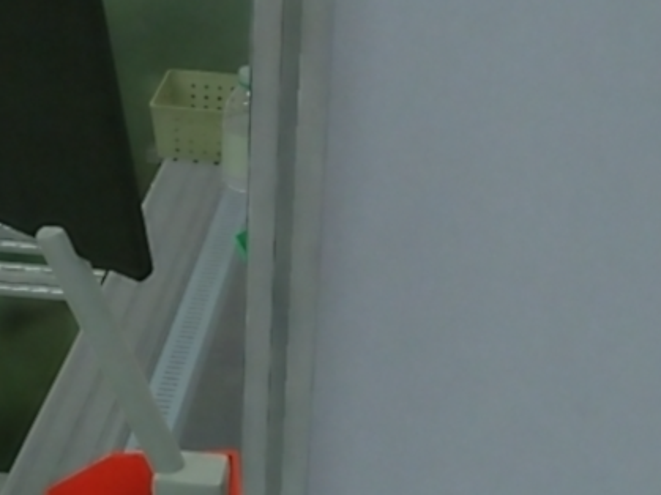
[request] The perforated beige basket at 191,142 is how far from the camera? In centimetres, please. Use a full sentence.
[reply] The range from the camera to the perforated beige basket at 191,142 is 207.6 cm.
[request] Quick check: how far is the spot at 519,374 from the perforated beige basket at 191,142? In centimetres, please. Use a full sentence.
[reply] Taking depth into account, the spot at 519,374 and the perforated beige basket at 191,142 are 146.7 cm apart.
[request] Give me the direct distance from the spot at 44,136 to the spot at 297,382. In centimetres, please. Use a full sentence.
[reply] The spot at 44,136 and the spot at 297,382 sit about 16.3 cm from each other.
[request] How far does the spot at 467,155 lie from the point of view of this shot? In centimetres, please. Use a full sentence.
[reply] Measured from the camera, the spot at 467,155 is 60.6 cm away.
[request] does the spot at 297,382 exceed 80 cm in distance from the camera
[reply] Nope
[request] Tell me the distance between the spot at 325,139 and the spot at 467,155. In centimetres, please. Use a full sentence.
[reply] The distance from the spot at 325,139 to the spot at 467,155 is 6.2 cm.
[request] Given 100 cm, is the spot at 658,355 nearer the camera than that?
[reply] Yep
